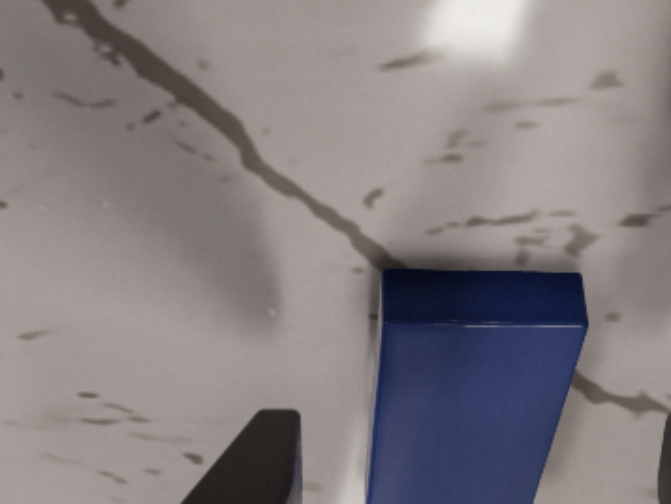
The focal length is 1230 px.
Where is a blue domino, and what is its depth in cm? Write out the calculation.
Location: (446, 388)
Edges: (370, 395), (563, 404)
Apparent span = √((563 − 370)² + (404 − 395)²) = 193 px
Actual span ≈ 2.0 cm
Depth = focal length × actual span ÷ apparent span = 1230 × 2.0 ÷ 193 = 12.7 cm
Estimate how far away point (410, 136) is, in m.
0.105
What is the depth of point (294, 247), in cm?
11.7
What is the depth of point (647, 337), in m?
0.129
